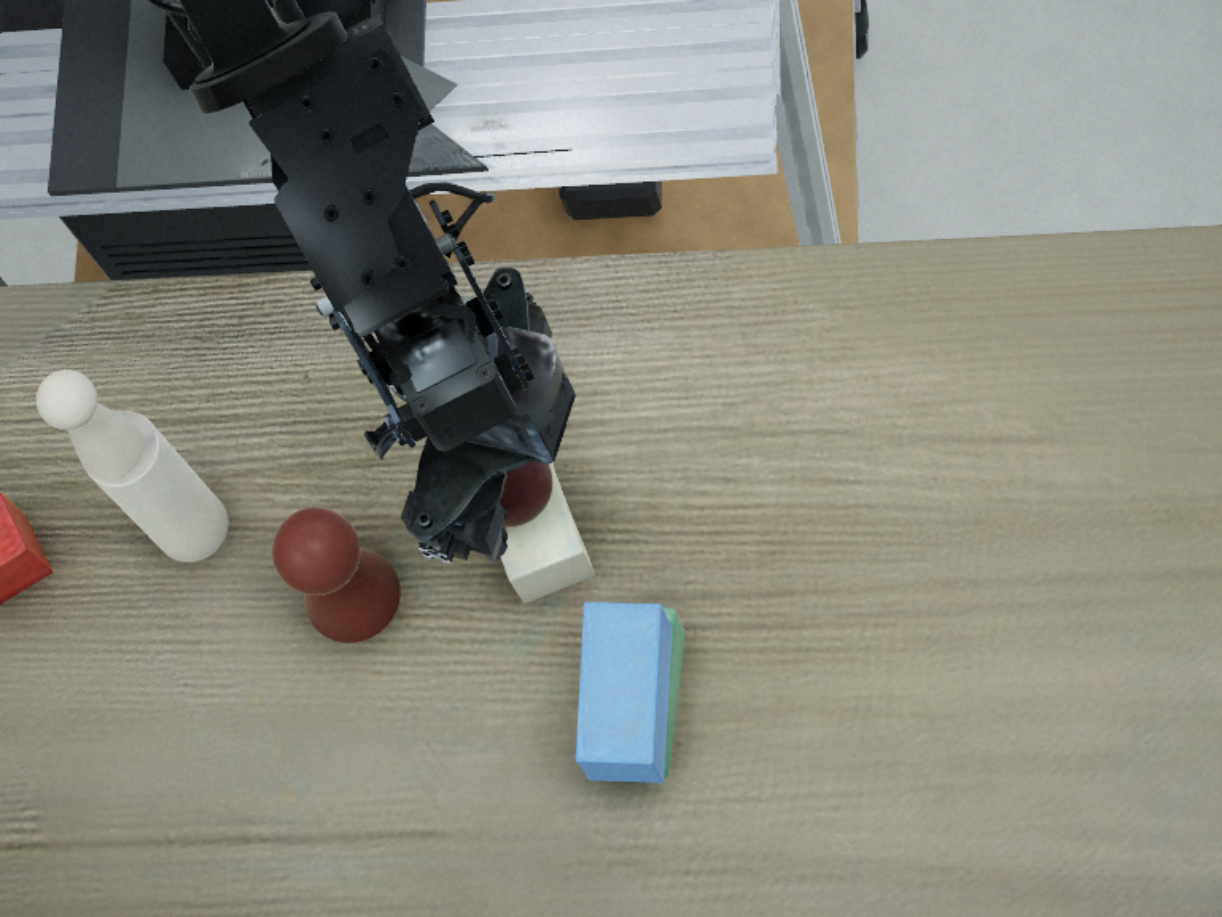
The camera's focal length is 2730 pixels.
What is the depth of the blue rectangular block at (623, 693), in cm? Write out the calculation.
True size ~ 6.3 cm
Edges: (619, 781), (628, 603)
Apparent size = sqrt((628 - 619)**2 + (781 - 603)**2) = 178 px
Depth = focal length * true size / apparent size = 2730 * 6.3 / 178 = 96.6 cm
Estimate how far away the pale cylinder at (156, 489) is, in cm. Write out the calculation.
True size ~ 3.0 cm
Edges: (129, 517), (185, 461)
Apparent size = sqrt((185 - 129)**2 + (517 - 461)**2) = 79 px
Depth = focal length * true size / apparent size = 2730 * 3.0 / 79 = 103.7 cm
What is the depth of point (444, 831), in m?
1.013
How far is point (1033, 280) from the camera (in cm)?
105.2
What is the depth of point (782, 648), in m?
1.017
